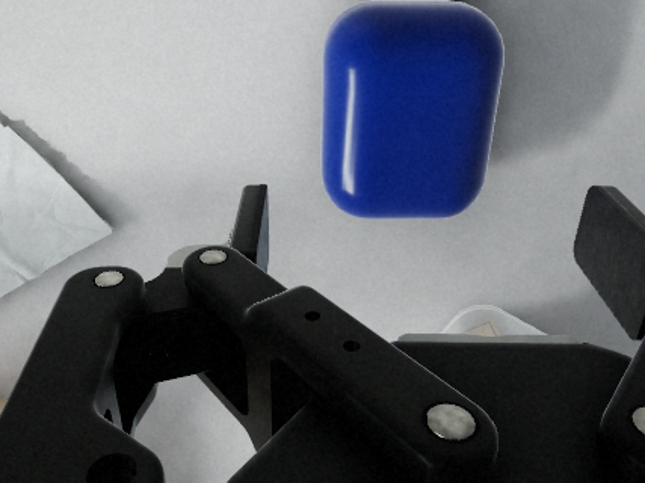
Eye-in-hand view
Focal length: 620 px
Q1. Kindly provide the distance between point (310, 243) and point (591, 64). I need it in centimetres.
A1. 15.4 cm

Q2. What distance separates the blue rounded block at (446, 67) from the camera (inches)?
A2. 8.8 in

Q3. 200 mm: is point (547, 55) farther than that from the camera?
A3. yes

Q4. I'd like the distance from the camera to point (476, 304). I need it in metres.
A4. 0.340 m

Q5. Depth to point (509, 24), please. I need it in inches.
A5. 10.5 in

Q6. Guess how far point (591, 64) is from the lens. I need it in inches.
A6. 10.9 in

